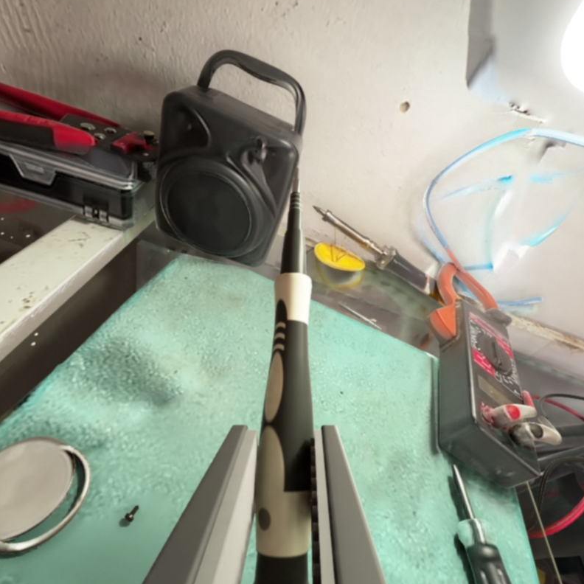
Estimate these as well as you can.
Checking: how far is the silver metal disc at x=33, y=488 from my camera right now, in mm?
157 mm
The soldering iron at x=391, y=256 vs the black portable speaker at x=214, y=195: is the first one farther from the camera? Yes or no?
yes
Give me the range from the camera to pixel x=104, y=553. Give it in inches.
6.0 in
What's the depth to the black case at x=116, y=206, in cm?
27.5 cm
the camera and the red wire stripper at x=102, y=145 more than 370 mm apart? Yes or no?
no
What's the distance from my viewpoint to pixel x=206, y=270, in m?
0.283 m
